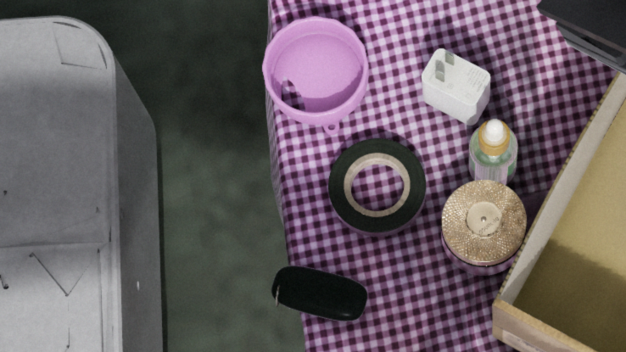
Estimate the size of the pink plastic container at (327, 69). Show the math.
True size ≈ 7.1 cm
Edges: (286, 115), (346, 25)
Size in pixels = √((346 − 286)² + (115 − 25)²) = 108 px
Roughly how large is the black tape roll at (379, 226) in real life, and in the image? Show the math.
True size ≈ 6.5 cm
Edges: (377, 138), (377, 236)
Size in pixels = 236 − 138 = 98 px
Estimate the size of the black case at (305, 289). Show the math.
True size ≈ 6.1 cm
Edges: (273, 282), (365, 304)
Size in pixels = √((365 − 273)² + (304 − 282)²) = 95 px
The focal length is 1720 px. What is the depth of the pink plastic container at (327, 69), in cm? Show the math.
Distance = focal length × true size ÷ size in pixels = 1720 × 7.1 ÷ 108 = 113.1 cm
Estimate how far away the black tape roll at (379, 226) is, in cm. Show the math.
Distance = focal length × true size ÷ size in pixels = 1720 × 6.5 ÷ 98 = 114.1 cm
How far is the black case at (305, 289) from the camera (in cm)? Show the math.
Distance = focal length × true size ÷ size in pixels = 1720 × 6.1 ÷ 95 = 110.4 cm
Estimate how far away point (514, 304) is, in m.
1.105
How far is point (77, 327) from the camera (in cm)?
131.4
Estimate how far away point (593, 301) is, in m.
1.104
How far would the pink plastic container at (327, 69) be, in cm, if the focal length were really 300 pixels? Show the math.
Distance = focal length × true size ÷ size in pixels = 300 × 7.1 ÷ 108 = 19.7 cm
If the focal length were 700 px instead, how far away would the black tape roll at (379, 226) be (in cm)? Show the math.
Distance = focal length × true size ÷ size in pixels = 700 × 6.5 ÷ 98 = 46.4 cm
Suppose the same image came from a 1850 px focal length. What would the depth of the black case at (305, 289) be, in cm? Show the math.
Distance = focal length × true size ÷ size in pixels = 1850 × 6.1 ÷ 95 = 118.8 cm
